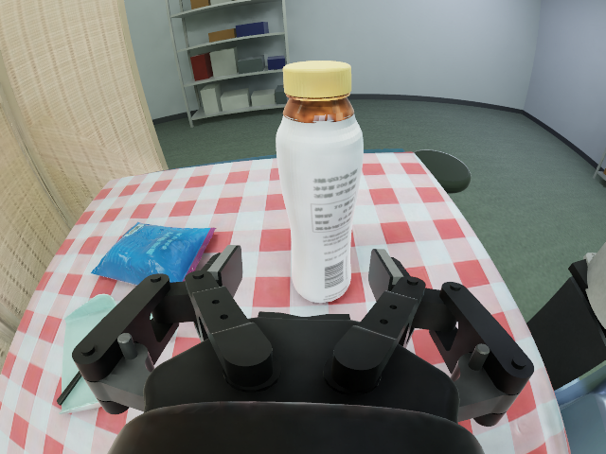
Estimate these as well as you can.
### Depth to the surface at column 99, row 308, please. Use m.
0.258 metres

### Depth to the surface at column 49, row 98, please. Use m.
0.465 metres

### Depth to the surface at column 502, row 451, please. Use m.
0.129 metres

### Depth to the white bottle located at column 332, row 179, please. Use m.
0.167 metres

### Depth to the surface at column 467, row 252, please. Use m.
0.307 metres

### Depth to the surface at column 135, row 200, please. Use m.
0.434 metres

